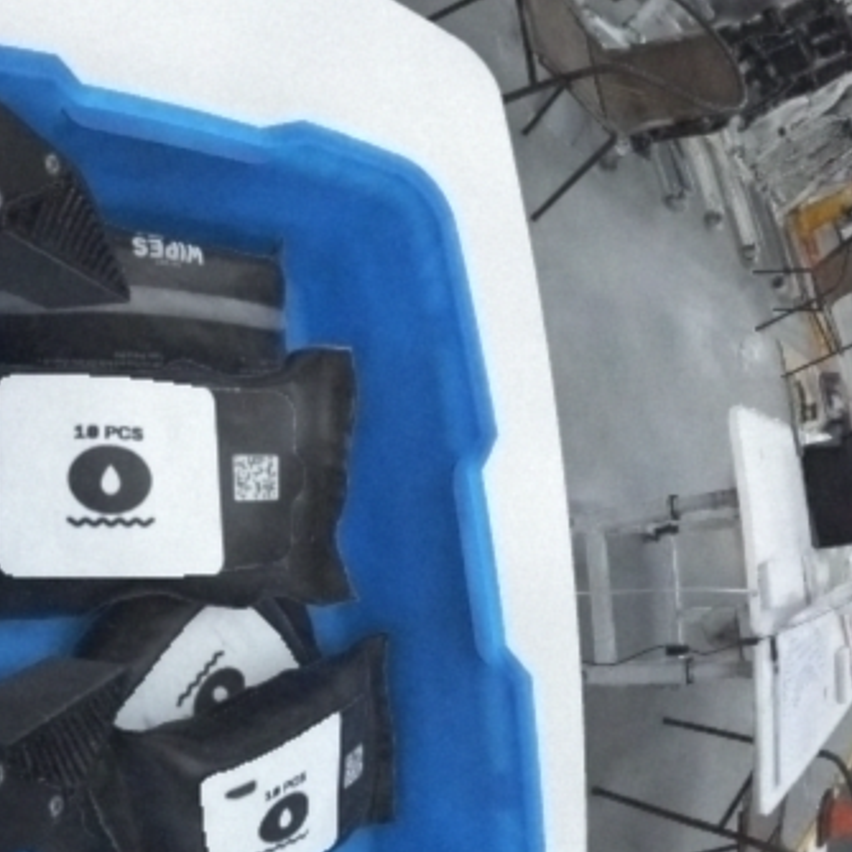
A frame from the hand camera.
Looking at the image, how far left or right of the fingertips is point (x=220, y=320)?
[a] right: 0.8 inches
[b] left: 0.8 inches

a

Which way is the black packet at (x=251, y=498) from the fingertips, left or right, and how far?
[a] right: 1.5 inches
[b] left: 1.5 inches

a

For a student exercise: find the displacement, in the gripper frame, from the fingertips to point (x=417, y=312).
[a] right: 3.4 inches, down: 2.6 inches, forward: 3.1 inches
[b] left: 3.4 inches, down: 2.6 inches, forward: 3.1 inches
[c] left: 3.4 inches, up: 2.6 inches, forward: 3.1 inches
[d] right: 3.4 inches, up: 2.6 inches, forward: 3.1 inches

d

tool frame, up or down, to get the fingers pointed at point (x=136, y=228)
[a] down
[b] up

b

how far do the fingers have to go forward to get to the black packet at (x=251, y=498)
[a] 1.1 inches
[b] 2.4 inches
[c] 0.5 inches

c

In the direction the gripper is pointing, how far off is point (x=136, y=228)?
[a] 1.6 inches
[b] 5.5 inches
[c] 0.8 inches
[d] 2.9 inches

a

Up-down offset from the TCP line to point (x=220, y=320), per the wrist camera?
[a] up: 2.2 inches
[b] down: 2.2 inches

a

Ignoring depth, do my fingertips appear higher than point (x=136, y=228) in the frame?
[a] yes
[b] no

b

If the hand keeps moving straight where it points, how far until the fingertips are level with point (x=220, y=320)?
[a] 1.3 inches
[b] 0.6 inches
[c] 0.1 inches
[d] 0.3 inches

a

